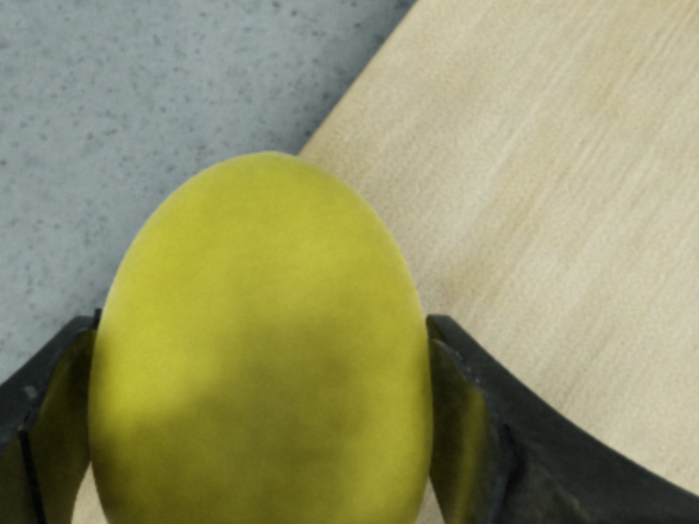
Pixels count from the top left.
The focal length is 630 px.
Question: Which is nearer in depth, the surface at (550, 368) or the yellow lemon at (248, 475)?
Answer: The yellow lemon at (248, 475).

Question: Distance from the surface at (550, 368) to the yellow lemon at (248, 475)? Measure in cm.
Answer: 11.8 centimetres.

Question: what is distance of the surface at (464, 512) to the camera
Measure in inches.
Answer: 3.6 inches.

